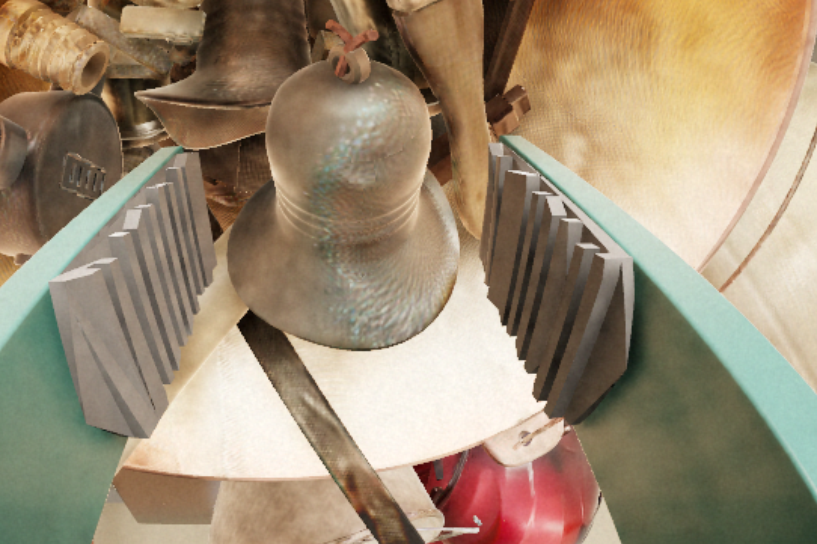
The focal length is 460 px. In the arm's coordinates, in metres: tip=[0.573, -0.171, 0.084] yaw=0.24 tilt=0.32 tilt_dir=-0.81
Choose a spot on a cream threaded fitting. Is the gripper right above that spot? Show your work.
Cream threaded fitting: pixel (26, 18)
Where the gripper would land: (324, 140)
Gap right in the picture ≈ -0.081 m
Gap up in the picture ≈ 0.032 m
Picture right, in the arm's axes = (cos(yaw), sin(yaw)) = (cos(0.24), sin(0.24)) = (0.971, 0.238)
Picture up, in the arm's axes = (-sin(yaw), cos(yaw)) = (-0.238, 0.971)
Move = gap right × picture right + gap up × picture up = -0.081 × (0.971, 0.238) + 0.032 × (-0.238, 0.971) = (-0.086, 0.012) m
Target = tip + move = (0.573, -0.171) + (-0.086, 0.012) = (0.487, -0.159) m
Length of the move = √((-0.086)² + 0.012²) = 0.087 m
Lined up (within 0.02 m)? 0.087 ≥ 0.02, so no
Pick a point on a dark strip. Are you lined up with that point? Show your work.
Dark strip: pixel (350, 466)
Where the gripper would land: (324, 140)
Gap right in the picture ≈ -0.002 m
Gap up in the picture ≈ -0.113 m
Picture right, in the arm's axes = (cos(yaw), sin(yaw)) = (cos(0.24), sin(0.24)) = (0.971, 0.238)
Picture up, in the arm's axes = (-sin(yaw), cos(yaw)) = (-0.238, 0.971)
Move = gap right × picture right + gap up × picture up = -0.002 × (0.971, 0.238) + (-0.113) × (-0.238, 0.971) = (0.025, -0.110) m
Target = tip + move = (0.573, -0.171) + (0.025, -0.110) = (0.598, -0.281) m
Length of the move = √(0.025² + (-0.110)²) = 0.113 m
Lined up (within 0.02 m)? 0.113 ≥ 0.02, so no
